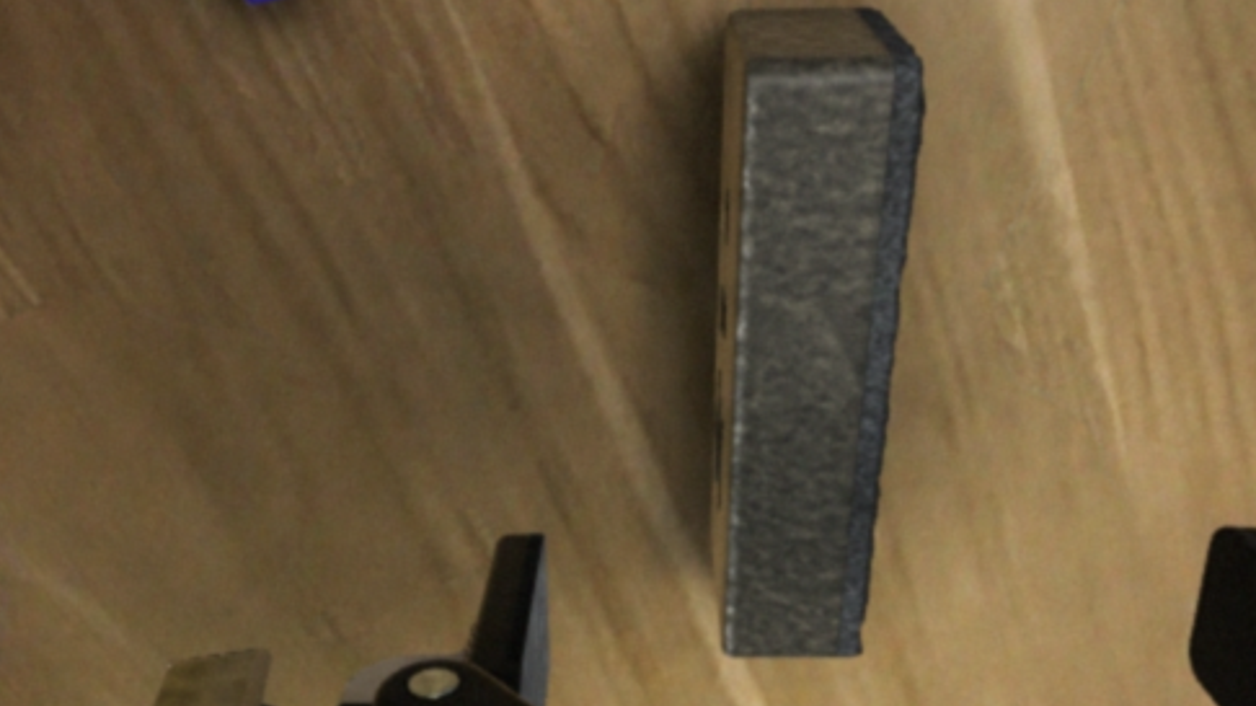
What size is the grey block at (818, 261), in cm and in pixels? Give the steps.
Actual span ≈ 12.8 cm
Edge pixels: (807, 656), (826, 7)
Apparent span = √((826 - 807)² + (656 - 7)²) = 649 px
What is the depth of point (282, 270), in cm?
26.8
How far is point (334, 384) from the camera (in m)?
0.282
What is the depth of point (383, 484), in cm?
29.6
